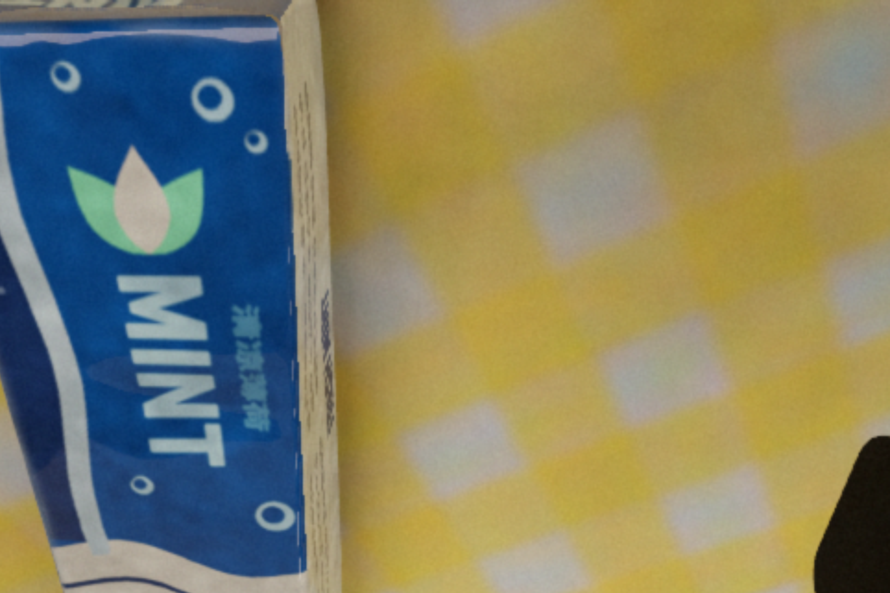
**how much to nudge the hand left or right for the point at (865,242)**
Right: 0.107 m

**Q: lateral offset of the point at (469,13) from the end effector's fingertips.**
Right: 0.016 m

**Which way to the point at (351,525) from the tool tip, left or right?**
Left

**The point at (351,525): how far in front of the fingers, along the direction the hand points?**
0.103 m

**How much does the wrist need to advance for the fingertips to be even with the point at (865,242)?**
0.104 m

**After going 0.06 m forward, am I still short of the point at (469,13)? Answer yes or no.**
Yes

